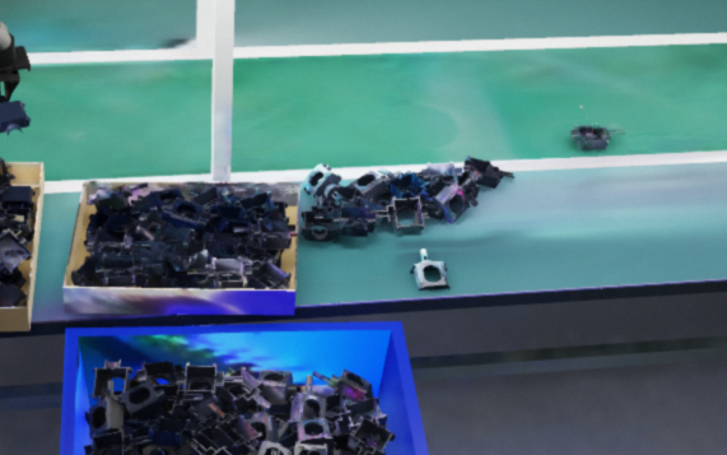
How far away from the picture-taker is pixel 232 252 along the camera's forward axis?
271.5 centimetres

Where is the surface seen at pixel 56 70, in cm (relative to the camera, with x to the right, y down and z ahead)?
(-68.4, -34.9, 327.3)

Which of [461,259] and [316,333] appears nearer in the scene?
[316,333]

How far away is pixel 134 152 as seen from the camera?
305.4cm

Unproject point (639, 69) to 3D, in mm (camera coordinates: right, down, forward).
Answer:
(651, -372, 3466)

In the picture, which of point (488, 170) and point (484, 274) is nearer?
point (484, 274)

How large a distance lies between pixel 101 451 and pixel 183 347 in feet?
0.816

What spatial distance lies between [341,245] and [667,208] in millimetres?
697

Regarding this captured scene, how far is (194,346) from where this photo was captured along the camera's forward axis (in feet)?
8.754

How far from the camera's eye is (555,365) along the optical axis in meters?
3.495

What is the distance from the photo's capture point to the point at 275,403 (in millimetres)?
2706

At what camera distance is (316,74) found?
10.964 feet

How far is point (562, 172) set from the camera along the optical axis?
10.212 feet

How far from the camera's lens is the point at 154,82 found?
3267mm

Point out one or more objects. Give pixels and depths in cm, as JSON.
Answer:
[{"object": "piled housing", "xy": [106, 238], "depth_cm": 273.2}]

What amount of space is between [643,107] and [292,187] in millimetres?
904

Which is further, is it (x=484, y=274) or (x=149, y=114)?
(x=149, y=114)

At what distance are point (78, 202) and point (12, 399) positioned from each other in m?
0.590
